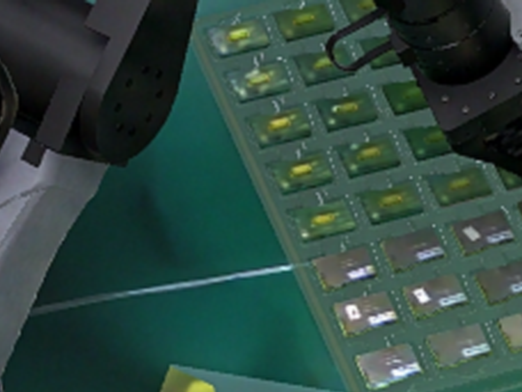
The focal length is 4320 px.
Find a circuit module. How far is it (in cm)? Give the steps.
Position in the image: (461, 191)
Endpoints: (433, 193), (484, 180)
Size in the image = √((484 - 433)² + (193 - 180)²) = 53 px
Physical size ≈ 3.0 cm
Distance from the camera = focal length · physical size / size in the image = 4320 · 3.0 / 53 = 244.5 cm
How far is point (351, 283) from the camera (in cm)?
235.9
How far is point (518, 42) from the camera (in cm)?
231.2
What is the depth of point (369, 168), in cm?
241.8
